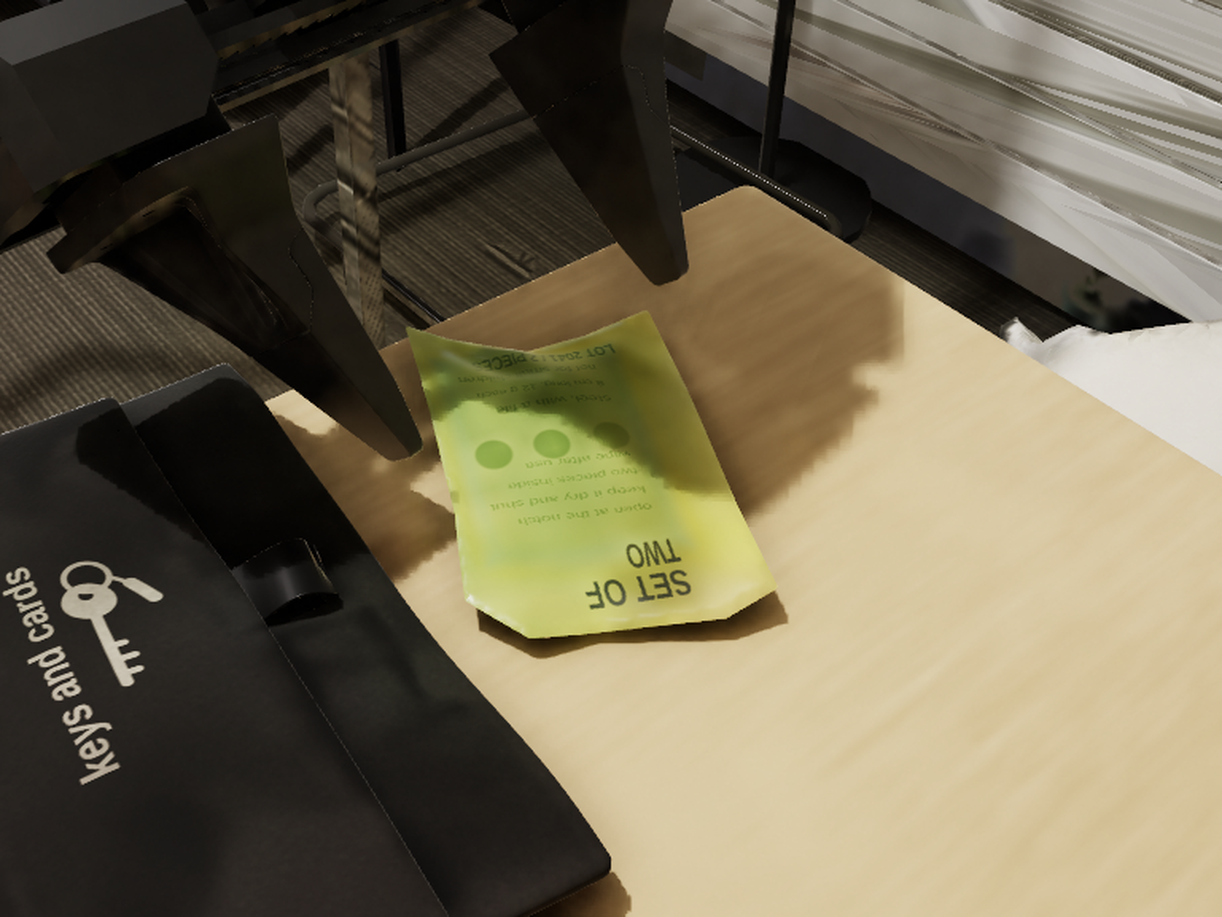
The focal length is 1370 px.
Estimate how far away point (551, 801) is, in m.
0.235
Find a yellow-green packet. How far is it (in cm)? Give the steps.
Position in the image: (640, 510)
Edge pixels: (450, 498), (709, 441)
Span in pixels = √((709 - 450)² + (498 - 441)²) = 265 px
True span ≈ 5.9 cm
Distance = focal length × true span / span in pixels = 1370 × 5.9 / 265 = 30.5 cm
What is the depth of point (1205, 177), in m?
1.327
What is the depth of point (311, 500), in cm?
28.5
